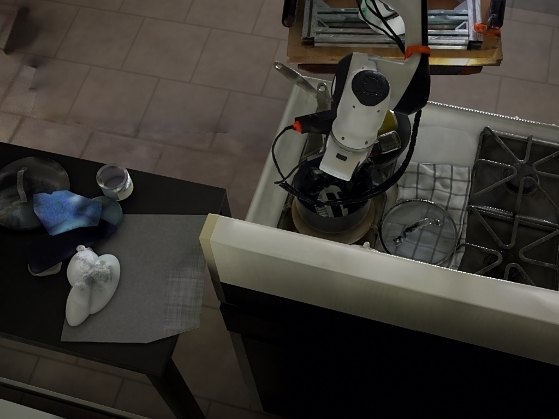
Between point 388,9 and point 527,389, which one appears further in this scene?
point 388,9

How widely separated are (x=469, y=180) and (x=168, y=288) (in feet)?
2.466

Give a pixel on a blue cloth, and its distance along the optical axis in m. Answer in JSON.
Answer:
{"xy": [58, 213], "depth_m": 1.880}

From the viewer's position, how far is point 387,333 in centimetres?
148.2

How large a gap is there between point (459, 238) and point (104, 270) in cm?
83.5

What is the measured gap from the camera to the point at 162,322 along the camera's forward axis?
5.722 ft

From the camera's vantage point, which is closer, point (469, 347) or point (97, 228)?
point (469, 347)

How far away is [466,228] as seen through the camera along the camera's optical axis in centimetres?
164.2

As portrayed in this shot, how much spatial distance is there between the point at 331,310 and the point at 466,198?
43.1 cm

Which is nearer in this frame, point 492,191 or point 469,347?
point 469,347

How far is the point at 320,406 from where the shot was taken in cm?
207.7

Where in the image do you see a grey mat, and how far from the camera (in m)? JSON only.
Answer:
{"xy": [167, 279], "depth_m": 1.797}

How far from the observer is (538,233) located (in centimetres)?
162.6

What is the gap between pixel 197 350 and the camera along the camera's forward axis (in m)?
2.479

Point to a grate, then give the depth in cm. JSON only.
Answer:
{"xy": [529, 145], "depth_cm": 168.6}

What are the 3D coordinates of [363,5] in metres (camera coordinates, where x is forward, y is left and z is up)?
(2.139, -0.244, 0.592)

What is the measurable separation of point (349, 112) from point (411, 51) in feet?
0.633

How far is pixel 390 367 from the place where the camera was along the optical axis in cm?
162.3

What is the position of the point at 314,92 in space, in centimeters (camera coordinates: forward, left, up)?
(171.5, -8.0, 27.2)

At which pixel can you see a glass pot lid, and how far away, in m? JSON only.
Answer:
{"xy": [416, 233], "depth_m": 1.599}

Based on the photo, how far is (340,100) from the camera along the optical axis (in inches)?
52.85
